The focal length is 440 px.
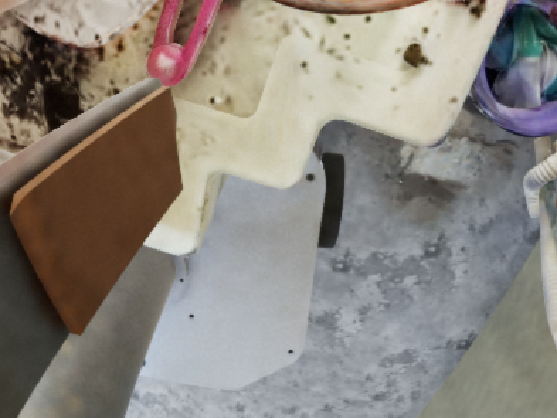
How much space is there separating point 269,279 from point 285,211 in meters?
0.125

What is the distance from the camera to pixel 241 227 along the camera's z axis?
0.622 meters

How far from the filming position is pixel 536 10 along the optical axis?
0.581 m

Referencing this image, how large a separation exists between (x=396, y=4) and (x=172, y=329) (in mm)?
737

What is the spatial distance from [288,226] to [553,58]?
53.7 cm

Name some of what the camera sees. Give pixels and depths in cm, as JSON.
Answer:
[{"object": "pink looped clip", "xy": [175, 58], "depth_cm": 18.1}]

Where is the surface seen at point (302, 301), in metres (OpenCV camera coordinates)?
(0.035, 0.146, 0.683)

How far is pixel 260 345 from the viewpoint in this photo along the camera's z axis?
0.743 m

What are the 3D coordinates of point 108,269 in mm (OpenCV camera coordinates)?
(-29, 11, 69)

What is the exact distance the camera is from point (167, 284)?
618 millimetres

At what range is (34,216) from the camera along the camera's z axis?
1.99 inches

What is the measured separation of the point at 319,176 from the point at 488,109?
318mm

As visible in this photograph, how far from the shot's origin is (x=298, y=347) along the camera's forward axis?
0.740 m

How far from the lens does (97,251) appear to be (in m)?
0.066

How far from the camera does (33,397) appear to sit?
13.66 inches
